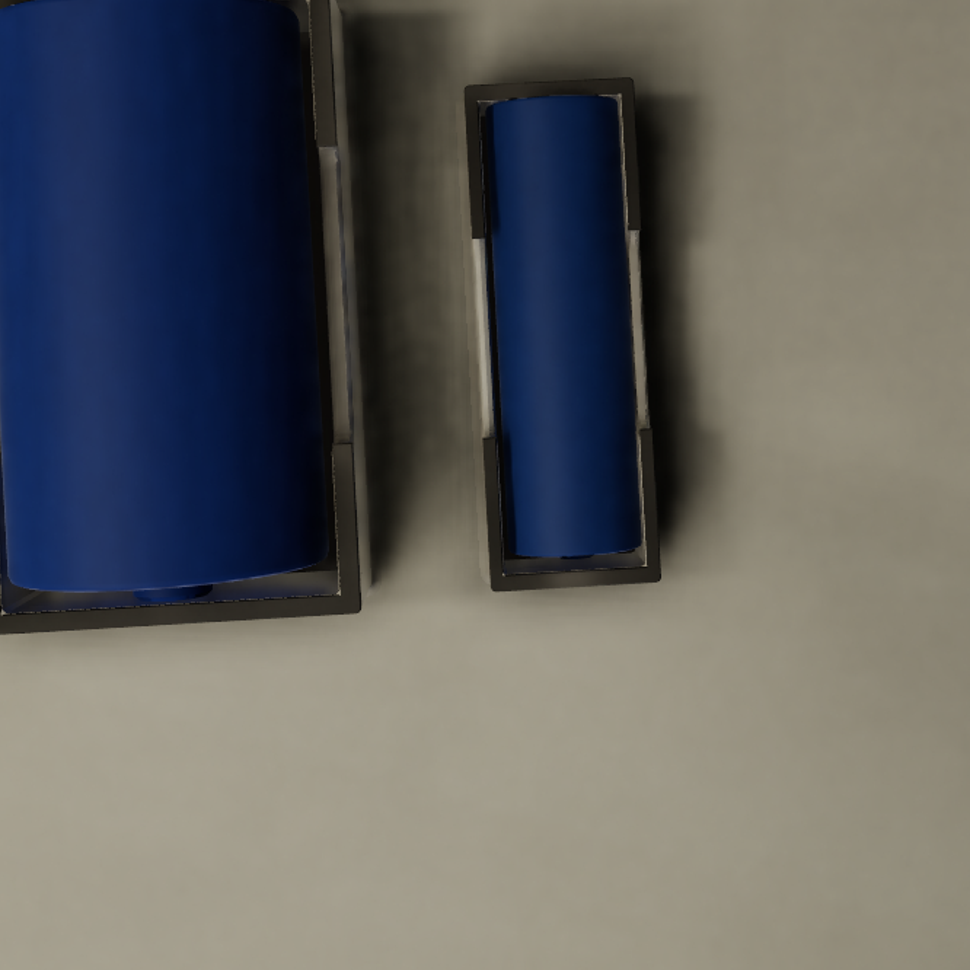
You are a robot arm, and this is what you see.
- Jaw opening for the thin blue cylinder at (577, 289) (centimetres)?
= 1.5
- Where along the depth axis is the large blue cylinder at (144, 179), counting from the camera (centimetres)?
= 17.3
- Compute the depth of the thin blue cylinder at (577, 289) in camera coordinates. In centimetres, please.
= 19.2
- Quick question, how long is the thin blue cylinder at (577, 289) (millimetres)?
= 49
